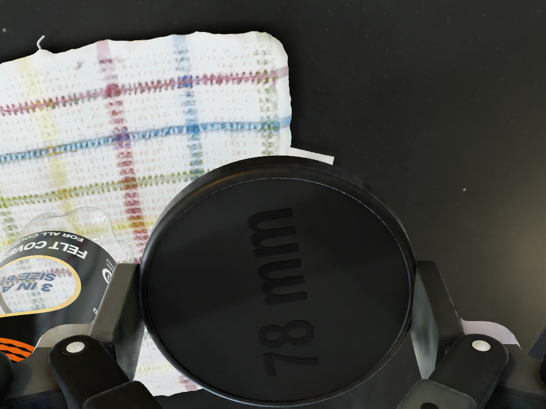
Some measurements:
**Question:** Depth reading at the black round lid at x=328, y=288? Answer in inches. No need to be exact. Just the number.
**Answer:** 7

**Question:** What's the 3D distance the black round lid at x=328, y=288 to the point at x=21, y=386? Answer in inches. No need to be exact. Just the number.
**Answer:** 3

**Question:** Straight-line distance, the point at x=156, y=264 to the point at x=96, y=278? Answer in inches. No need to be exact. Just the number.
**Answer:** 7

**Question:** Okay, the point at x=280, y=324 versus the point at x=415, y=115: which one's closer to the camera?
**Answer:** point at x=280, y=324

